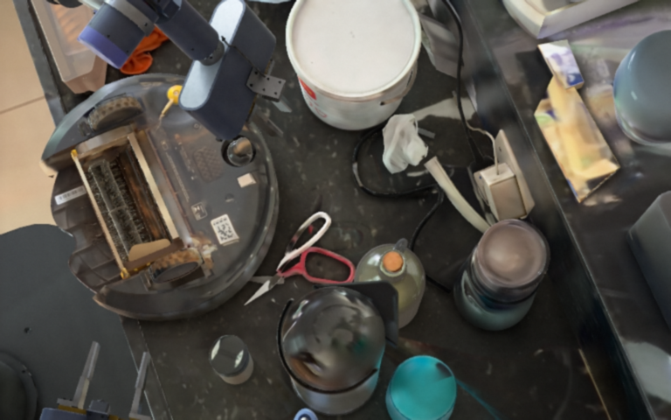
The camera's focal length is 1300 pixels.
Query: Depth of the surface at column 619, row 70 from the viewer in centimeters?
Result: about 160 cm
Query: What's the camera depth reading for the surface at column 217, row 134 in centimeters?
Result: about 164 cm
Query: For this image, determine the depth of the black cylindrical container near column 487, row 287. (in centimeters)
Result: about 168 cm
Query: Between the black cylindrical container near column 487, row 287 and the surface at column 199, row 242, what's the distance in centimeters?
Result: about 40 cm
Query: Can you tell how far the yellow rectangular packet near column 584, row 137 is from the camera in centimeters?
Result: about 167 cm
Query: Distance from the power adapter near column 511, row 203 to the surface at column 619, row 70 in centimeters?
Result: about 27 cm
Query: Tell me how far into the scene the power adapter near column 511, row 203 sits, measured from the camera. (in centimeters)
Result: about 178 cm
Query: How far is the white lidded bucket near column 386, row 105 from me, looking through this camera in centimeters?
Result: about 185 cm
